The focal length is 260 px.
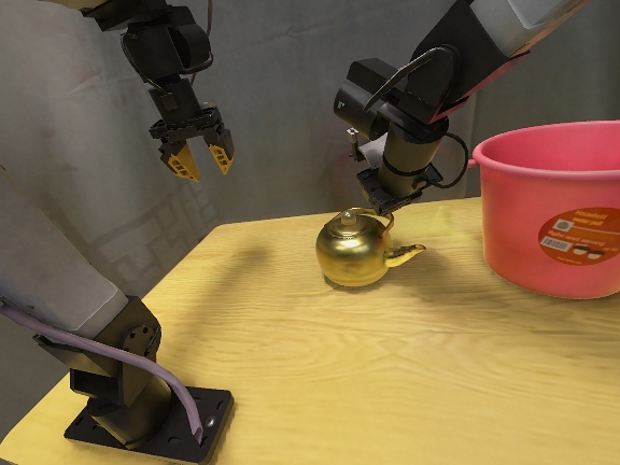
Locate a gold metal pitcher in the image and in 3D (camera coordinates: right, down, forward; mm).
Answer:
(343, 268), at (52, 56, 405)

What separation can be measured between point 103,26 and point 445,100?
0.398m

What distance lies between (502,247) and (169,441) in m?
0.468

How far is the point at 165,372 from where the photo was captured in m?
0.219

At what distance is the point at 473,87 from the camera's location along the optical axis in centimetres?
20.8

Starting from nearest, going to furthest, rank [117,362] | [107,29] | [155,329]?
[117,362]
[155,329]
[107,29]

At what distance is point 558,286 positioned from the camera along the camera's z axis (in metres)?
0.335

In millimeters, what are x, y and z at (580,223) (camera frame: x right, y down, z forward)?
(285, -10, 283)

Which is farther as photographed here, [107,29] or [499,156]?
[499,156]

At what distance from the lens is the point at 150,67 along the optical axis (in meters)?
0.318

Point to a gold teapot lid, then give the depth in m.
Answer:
(338,228), 0.426 m

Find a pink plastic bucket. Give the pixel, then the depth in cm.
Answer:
[536,183], 28.8 cm

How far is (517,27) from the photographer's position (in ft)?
0.584

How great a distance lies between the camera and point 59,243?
21.0cm

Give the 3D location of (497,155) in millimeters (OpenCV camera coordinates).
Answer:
(289, -119, 409)

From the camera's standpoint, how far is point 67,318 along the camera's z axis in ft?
0.687

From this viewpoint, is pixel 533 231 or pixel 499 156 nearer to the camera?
pixel 533 231

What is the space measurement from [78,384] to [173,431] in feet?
0.363

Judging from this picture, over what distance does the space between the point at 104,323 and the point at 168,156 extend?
252mm

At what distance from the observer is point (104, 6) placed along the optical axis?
10.89 inches
